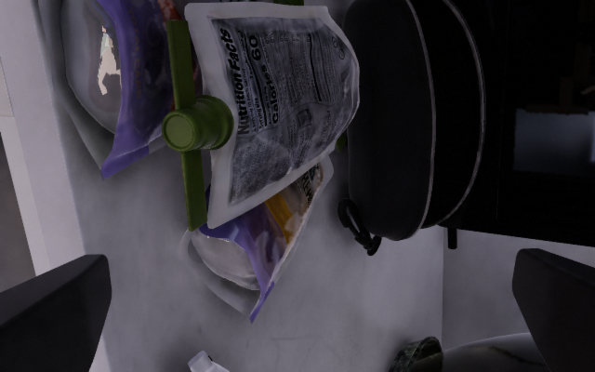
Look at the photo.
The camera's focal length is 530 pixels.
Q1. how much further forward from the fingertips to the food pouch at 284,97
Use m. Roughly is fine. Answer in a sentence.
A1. The remaining forward travel before the fingers are even with the food pouch at 284,97 is 0.11 m.

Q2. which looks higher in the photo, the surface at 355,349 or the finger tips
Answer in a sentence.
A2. In the photo, the finger tips appear higher than the surface at 355,349.

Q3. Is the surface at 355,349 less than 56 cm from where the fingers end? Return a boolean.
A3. true

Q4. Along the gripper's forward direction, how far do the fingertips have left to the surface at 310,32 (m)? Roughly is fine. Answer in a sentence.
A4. Moving straight along its axis, the tool tip reaches the level of the surface at 310,32 after 0.14 m.

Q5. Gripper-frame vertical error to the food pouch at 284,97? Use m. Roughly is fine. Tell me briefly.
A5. Move 0.02 m up.

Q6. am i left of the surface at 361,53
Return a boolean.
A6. true

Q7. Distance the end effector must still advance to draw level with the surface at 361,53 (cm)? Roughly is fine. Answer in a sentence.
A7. Measured along the approach axis, the fingertips are short of the surface at 361,53 by 21 cm.

